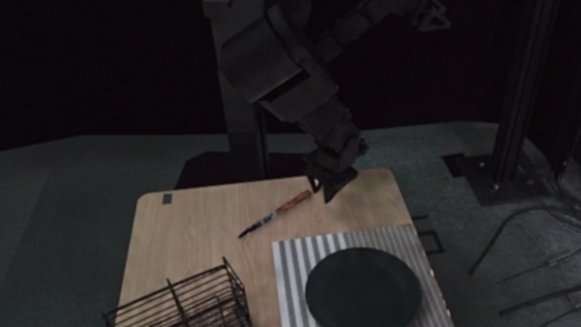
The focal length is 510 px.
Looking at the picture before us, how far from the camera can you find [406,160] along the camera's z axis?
2.217 meters

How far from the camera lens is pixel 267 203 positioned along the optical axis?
116.3cm

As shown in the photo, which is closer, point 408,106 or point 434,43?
point 434,43

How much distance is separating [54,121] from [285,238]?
1.428 metres

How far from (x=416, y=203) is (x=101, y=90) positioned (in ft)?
4.253

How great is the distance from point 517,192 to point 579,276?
1.380ft

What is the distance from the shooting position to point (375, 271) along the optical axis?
97.8cm

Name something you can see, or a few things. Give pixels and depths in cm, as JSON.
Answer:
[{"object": "knife", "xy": [269, 217], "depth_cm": 111.7}, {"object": "round plate", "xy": [370, 300], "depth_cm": 92.7}]

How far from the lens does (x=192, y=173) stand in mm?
1839

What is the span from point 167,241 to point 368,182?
0.469m

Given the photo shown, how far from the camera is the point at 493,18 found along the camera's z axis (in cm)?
181.5

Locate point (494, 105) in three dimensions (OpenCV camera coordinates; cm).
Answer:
(82.1, -23.5, 202.7)

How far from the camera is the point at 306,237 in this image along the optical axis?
1.073m

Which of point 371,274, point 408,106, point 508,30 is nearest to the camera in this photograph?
point 371,274

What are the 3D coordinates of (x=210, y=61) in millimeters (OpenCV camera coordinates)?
(-292, -373, 1913)

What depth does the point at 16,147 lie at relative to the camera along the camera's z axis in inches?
83.54

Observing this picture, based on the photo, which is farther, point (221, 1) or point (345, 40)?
point (345, 40)

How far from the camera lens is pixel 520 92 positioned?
179.4 cm
